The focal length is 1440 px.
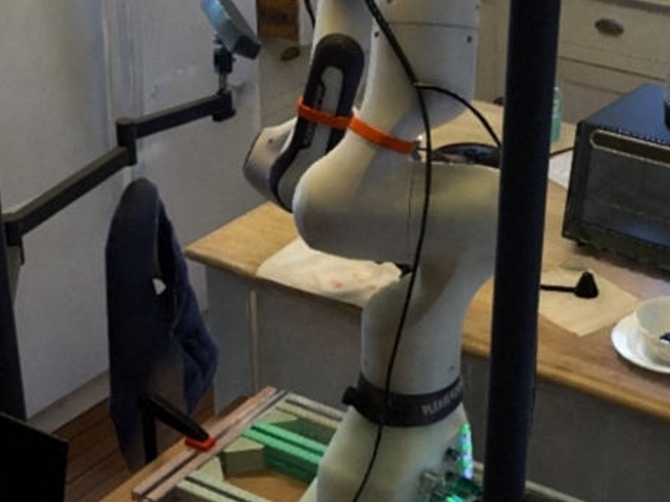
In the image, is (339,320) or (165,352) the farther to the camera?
(339,320)

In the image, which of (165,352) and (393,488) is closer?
(393,488)

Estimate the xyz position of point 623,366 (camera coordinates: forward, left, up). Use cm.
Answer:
(189.5, -38.1, -15.2)

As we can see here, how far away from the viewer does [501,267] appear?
41.57 inches

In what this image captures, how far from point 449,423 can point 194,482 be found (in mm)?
322

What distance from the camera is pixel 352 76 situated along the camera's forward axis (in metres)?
1.704

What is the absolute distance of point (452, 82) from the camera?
1464mm

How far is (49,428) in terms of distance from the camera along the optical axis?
3358 mm

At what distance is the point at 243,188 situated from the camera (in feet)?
12.119

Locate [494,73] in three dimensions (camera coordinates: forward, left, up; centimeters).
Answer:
(377.7, -41.8, 46.4)

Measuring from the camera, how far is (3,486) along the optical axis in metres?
1.108

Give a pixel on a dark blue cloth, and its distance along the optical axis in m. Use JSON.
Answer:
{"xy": [142, 271], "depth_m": 1.838}

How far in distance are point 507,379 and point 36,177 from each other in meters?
2.150

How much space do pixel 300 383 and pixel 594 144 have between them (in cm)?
58.3

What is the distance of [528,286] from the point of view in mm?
1057

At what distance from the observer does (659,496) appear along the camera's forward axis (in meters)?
1.907

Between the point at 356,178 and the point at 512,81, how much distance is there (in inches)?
19.64

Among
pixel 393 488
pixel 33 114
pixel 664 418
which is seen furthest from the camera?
pixel 33 114
